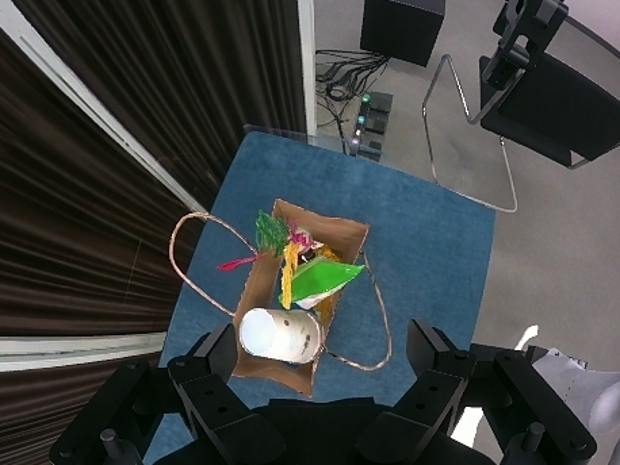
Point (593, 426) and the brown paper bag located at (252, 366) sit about 55.3cm from each other.
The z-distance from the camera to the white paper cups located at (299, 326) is 34.0cm.
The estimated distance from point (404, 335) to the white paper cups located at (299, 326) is 29.2cm.
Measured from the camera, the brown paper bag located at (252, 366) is 35.6cm away.
